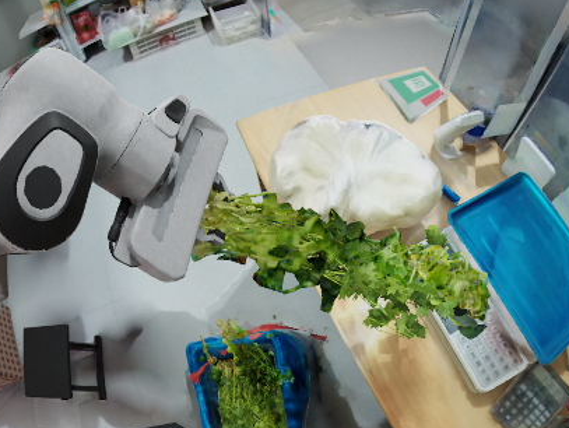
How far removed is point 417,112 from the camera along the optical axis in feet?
2.727

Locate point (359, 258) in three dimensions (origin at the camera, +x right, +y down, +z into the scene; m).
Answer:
(0.103, 0.061, 0.456)

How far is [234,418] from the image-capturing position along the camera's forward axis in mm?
1040

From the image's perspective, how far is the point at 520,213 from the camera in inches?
22.03

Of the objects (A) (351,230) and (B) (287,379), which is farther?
(B) (287,379)

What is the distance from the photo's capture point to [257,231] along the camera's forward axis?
0.434m

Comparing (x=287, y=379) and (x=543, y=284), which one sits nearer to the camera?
(x=543, y=284)

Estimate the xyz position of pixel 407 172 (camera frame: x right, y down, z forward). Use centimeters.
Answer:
(22.8, -7.8, 60.4)

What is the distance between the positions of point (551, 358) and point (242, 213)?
0.555m

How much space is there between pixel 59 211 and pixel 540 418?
794mm

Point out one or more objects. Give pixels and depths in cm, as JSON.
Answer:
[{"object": "black calculator", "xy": [530, 392], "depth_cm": 46.4}, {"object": "blue plastic tray", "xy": [541, 287], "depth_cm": 48.5}]

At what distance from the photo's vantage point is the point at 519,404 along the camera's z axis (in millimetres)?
464

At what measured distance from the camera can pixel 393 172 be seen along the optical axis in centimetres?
60.4

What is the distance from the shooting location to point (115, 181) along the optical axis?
299mm

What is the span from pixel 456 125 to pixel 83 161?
696mm

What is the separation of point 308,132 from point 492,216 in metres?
0.403

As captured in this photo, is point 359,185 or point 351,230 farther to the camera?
point 359,185

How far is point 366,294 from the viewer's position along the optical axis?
0.430m
